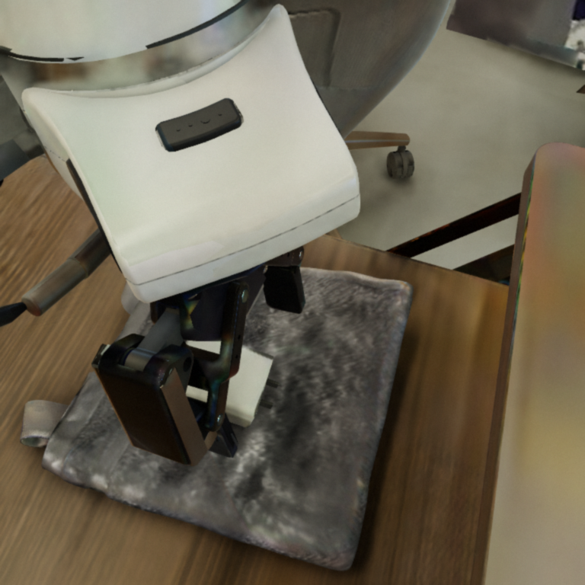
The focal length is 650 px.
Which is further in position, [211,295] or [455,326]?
[455,326]

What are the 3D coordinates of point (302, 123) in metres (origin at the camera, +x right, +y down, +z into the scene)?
(0.002, -0.042, 0.162)

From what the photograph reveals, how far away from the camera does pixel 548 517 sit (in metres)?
0.231

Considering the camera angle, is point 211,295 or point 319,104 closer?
point 319,104

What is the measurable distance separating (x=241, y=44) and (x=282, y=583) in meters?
0.267

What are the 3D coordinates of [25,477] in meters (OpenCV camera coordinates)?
(-0.145, 0.100, 0.351)

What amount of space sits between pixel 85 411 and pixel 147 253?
0.758 ft

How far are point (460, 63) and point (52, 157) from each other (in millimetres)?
1763

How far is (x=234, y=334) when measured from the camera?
271 mm

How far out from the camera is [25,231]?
44.5 cm

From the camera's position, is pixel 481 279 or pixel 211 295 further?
pixel 481 279

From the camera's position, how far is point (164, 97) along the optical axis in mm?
166

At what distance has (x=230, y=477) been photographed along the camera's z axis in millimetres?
339

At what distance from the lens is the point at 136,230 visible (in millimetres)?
151

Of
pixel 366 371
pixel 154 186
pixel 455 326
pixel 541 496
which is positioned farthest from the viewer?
pixel 455 326

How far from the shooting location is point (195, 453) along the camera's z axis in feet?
0.868

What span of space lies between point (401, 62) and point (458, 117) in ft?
2.554

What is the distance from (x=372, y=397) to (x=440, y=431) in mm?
55

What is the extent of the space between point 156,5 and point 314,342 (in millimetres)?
253

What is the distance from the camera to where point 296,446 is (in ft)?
1.136

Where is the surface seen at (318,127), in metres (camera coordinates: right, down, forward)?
(0.006, -0.041, 0.162)

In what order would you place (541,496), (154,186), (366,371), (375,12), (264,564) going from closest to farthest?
(154,186)
(541,496)
(264,564)
(366,371)
(375,12)

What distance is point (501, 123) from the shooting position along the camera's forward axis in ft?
5.366
